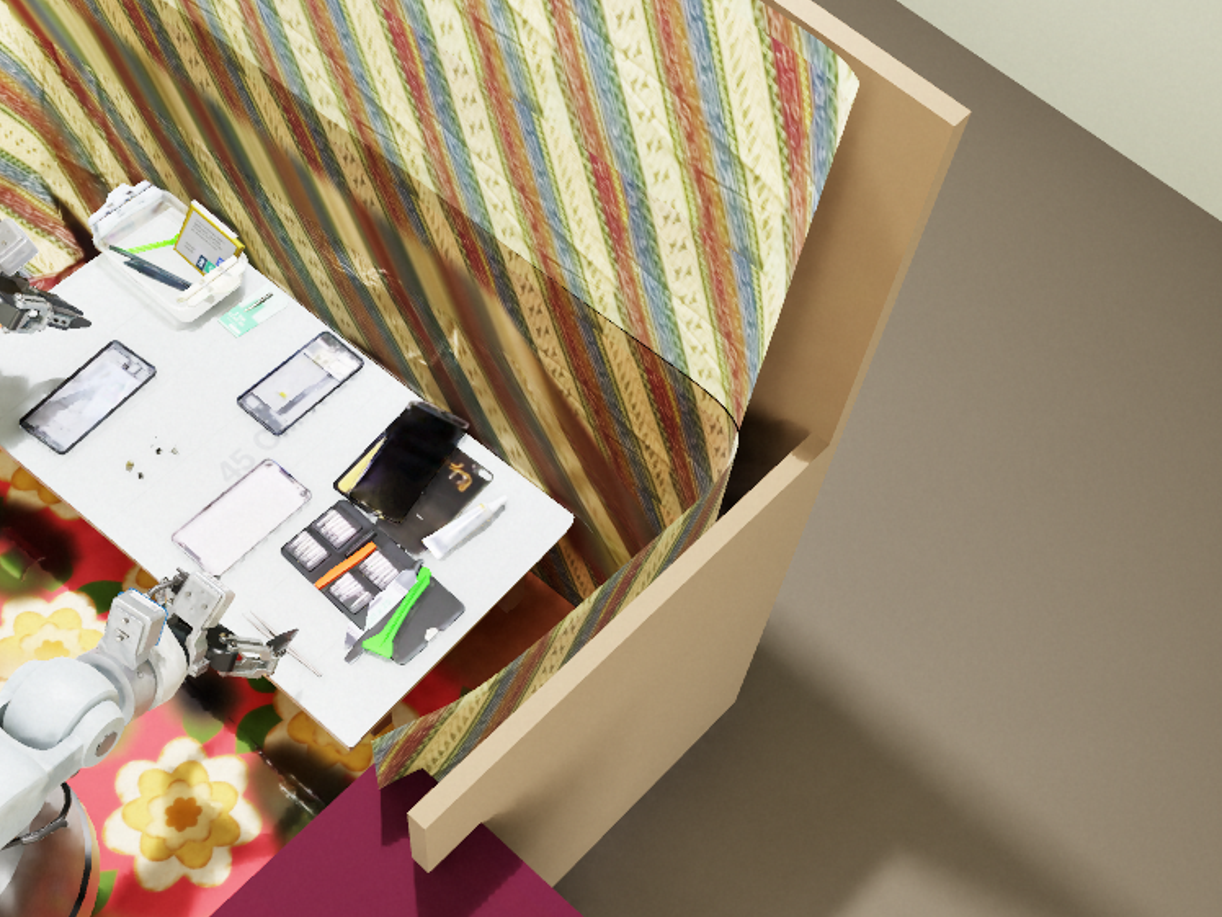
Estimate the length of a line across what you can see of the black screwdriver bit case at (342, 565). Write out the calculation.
Real span ≈ 10.2 cm
Edges: (319, 591), (378, 528)
Apparent span = √((378 - 319)² + (591 - 528)²) = 86 px
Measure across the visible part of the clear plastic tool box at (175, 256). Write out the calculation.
Real span ≈ 18.7 cm
Edges: (106, 200), (224, 297)
Apparent span = √((224 - 106)² + (297 - 200)²) = 153 px
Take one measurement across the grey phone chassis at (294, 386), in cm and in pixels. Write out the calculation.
Real span ≈ 14.7 cm
Edges: (254, 419), (346, 346)
Apparent span = √((346 - 254)² + (419 - 346)²) = 117 px
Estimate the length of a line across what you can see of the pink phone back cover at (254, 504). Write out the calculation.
Real span ≈ 15.4 cm
Edges: (191, 559), (290, 474)
Apparent span = √((290 - 191)² + (559 - 474)²) = 130 px
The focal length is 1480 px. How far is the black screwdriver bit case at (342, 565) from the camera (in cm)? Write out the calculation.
Depth = focal length · real span / apparent span = 1480 · 10.2 / 86 = 175.5 cm
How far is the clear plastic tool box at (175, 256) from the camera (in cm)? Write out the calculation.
Depth = focal length · real span / apparent span = 1480 · 18.7 / 153 = 180.9 cm
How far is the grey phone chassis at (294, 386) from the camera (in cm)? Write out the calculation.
Depth = focal length · real span / apparent span = 1480 · 14.7 / 117 = 185.9 cm
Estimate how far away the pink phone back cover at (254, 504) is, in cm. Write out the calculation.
Depth = focal length · real span / apparent span = 1480 · 15.4 / 130 = 175.3 cm
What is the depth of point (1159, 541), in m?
2.092
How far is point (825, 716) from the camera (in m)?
1.929
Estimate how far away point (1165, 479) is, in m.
2.140
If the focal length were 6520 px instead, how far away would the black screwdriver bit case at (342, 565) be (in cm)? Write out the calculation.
Depth = focal length · real span / apparent span = 6520 · 10.2 / 86 = 773.3 cm
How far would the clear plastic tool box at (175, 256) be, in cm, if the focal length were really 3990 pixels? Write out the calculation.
Depth = focal length · real span / apparent span = 3990 · 18.7 / 153 = 487.7 cm
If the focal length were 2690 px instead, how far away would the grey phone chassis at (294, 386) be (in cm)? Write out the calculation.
Depth = focal length · real span / apparent span = 2690 · 14.7 / 117 = 338.0 cm
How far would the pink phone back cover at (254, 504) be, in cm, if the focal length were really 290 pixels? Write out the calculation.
Depth = focal length · real span / apparent span = 290 · 15.4 / 130 = 34.4 cm
